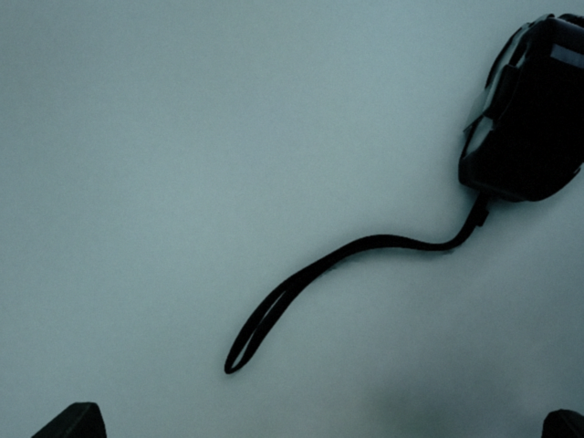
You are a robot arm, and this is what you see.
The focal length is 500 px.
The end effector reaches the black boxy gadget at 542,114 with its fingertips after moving 9.6 cm to the right, 1.8 cm up and 14.1 cm forward.
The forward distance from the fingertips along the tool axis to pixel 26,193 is 18.6 cm.
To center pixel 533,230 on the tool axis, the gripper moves 12.6 cm to the right and 6.4 cm down.
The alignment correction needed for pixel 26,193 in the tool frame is 16.7 cm to the left and 4.9 cm down.
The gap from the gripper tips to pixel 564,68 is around 18.5 cm.
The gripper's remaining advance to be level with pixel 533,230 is 17.9 cm.
